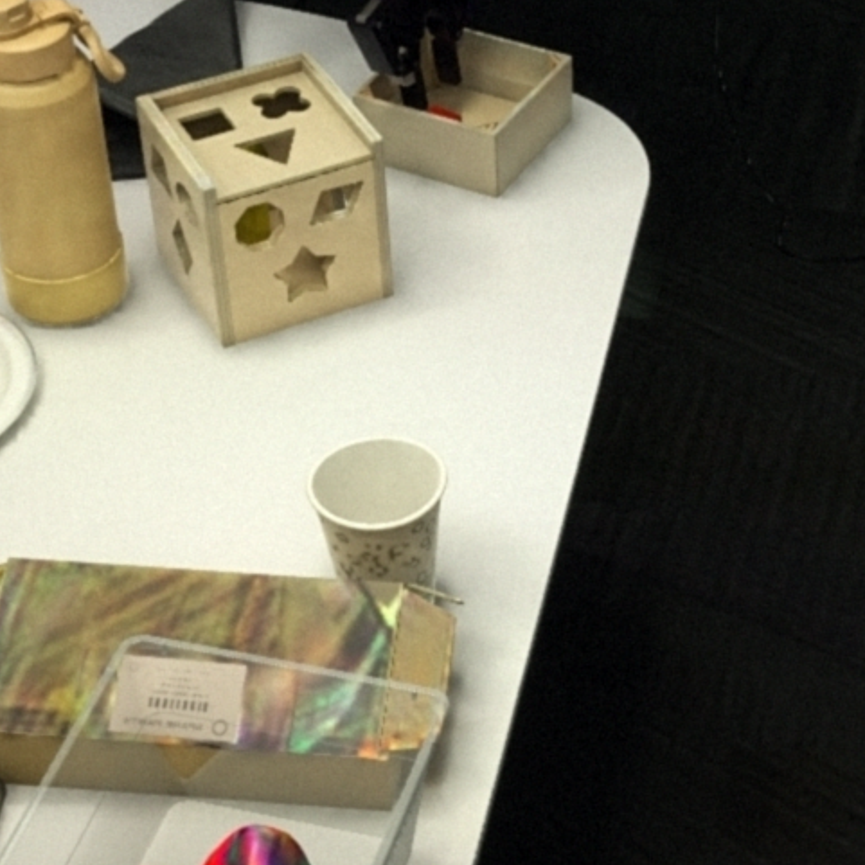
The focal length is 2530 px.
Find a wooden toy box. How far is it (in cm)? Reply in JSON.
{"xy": [205, 207], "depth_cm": 179.0}
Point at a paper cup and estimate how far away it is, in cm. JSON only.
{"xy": [385, 500], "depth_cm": 165.1}
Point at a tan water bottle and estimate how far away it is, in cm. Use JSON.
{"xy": [47, 124], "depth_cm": 178.1}
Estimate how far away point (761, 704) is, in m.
2.611
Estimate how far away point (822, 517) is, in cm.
283.0
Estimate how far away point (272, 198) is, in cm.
181.2
